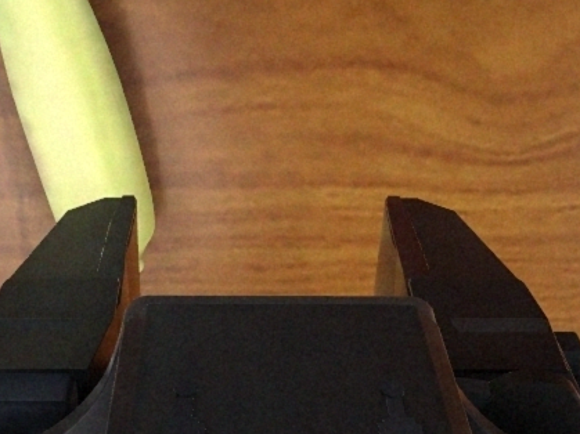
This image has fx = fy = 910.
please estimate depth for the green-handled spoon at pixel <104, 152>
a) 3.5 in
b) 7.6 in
b
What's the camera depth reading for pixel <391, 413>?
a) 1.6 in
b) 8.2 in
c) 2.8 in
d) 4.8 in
c
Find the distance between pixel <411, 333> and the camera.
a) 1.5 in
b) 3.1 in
b
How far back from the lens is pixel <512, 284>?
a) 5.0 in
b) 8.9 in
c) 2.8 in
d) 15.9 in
a
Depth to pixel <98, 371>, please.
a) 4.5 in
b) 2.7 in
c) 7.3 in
a
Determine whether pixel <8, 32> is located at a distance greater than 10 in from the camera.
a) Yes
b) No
b
